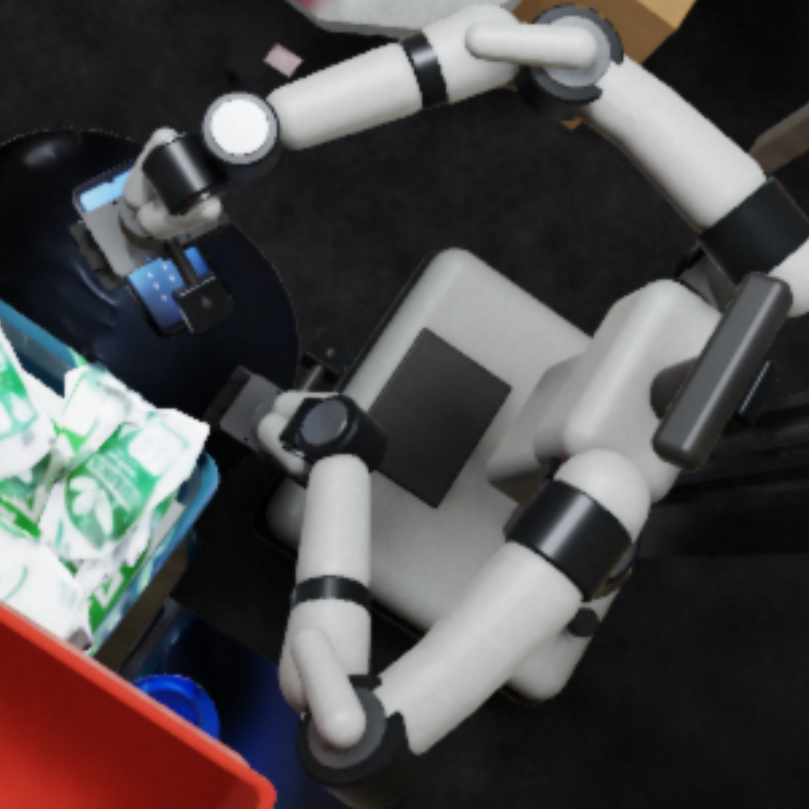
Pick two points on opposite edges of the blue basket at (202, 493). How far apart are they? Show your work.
Real span ≈ 16.4 cm
Opposite edges: (112, 633), (214, 459)
Span in pixels = √((214 − 112)² + (633 − 459)²) = 202 px
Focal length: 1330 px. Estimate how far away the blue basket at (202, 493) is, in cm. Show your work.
Depth = focal length × real span / span in pixels = 1330 × 16.4 / 202 = 108.0 cm
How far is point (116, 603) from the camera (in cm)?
111.3
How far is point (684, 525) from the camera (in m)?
1.367
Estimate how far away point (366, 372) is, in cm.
180.8
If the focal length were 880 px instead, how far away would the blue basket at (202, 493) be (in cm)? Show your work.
Depth = focal length × real span / span in pixels = 880 × 16.4 / 202 = 71.4 cm
